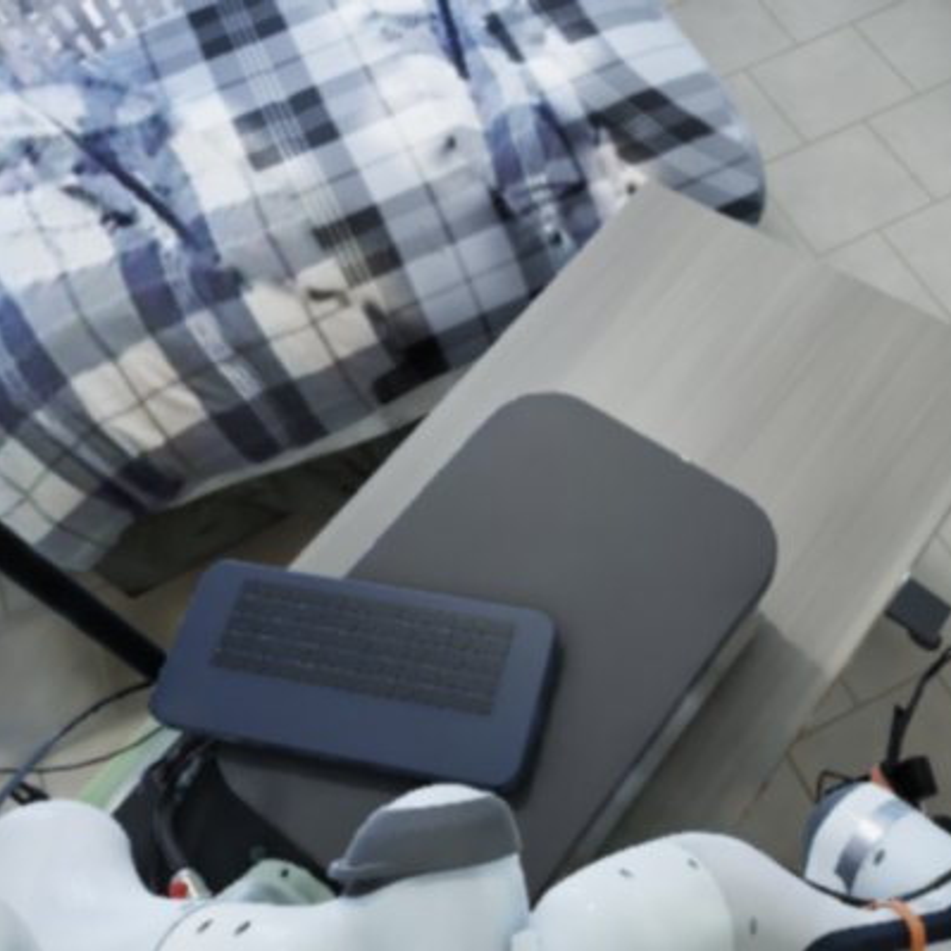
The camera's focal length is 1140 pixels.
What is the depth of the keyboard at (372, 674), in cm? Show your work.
True span ≈ 37.2 cm
Edges: (176, 636), (543, 707)
Span in the image = √((543 − 176)² + (707 − 636)²) = 374 px
Depth = focal length × true span / span in the image = 1140 × 37.2 / 374 = 113.4 cm
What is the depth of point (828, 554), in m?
1.317
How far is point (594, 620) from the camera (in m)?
1.099
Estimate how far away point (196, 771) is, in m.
1.200
